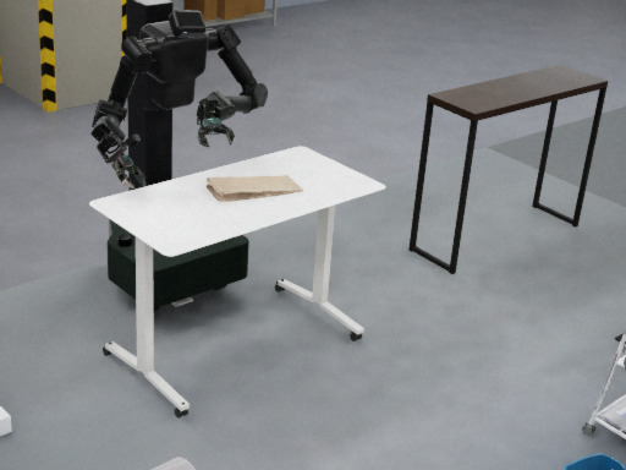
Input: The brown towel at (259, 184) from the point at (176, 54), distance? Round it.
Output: 0.7 meters
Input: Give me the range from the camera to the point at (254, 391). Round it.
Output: 4.5 meters
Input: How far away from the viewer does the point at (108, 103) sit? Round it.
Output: 4.6 meters
